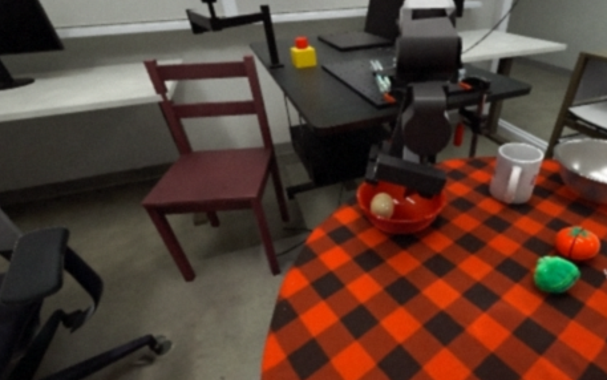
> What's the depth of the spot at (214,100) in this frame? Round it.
Maybe 230 centimetres.
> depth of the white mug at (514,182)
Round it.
Around 51 centimetres.
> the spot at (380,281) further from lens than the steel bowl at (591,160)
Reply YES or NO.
NO
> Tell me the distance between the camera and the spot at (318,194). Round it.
Roughly 203 centimetres from the viewpoint.
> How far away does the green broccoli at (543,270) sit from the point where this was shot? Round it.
Roughly 38 centimetres from the viewpoint.
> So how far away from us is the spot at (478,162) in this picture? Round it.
71 centimetres.
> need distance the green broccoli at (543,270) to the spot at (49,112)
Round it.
Somewhere around 175 centimetres.
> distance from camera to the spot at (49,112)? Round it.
Somewhere near 150 centimetres.
